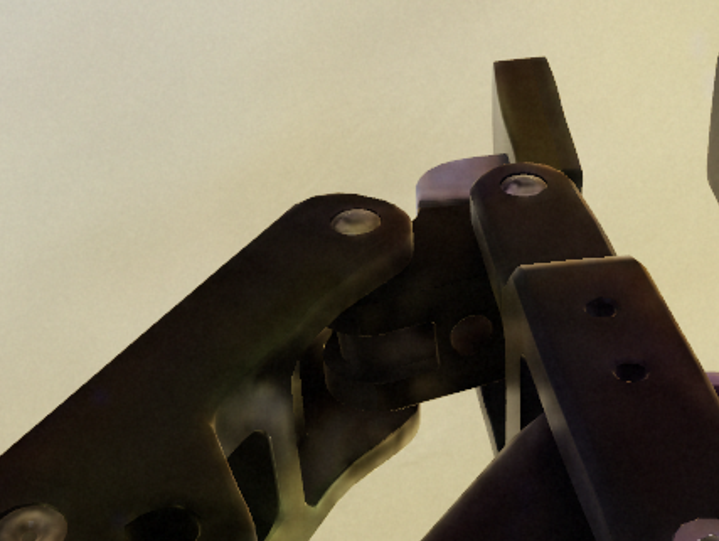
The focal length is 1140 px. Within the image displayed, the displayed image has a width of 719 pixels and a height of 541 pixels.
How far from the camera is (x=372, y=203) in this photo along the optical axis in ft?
0.394

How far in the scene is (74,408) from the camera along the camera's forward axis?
0.309ft

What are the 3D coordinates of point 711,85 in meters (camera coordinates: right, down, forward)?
(0.180, -0.095, 0.571)

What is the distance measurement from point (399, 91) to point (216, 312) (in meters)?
0.569

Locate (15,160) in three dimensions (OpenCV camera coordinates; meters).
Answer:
(-0.234, -0.075, 0.790)

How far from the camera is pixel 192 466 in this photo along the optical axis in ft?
0.286

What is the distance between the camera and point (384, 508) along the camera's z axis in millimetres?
560

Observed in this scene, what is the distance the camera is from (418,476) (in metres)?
0.559

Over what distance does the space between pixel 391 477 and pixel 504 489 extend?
19.16 inches

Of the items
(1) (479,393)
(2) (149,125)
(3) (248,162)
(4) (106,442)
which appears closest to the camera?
(4) (106,442)

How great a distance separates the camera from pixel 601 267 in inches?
3.89

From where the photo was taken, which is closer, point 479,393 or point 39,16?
point 479,393

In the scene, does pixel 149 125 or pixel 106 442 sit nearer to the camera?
pixel 106 442

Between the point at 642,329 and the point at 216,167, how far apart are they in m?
0.626

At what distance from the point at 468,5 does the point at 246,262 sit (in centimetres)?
58.0

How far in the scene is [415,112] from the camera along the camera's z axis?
2.136ft

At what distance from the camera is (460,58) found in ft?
2.139

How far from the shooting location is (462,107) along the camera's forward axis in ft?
2.090

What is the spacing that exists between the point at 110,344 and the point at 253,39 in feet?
0.701

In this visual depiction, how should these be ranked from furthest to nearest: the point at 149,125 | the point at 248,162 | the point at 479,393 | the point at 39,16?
the point at 39,16, the point at 149,125, the point at 248,162, the point at 479,393

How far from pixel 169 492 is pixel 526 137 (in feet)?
0.230

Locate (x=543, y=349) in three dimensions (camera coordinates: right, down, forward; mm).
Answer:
(15, 6, 90)
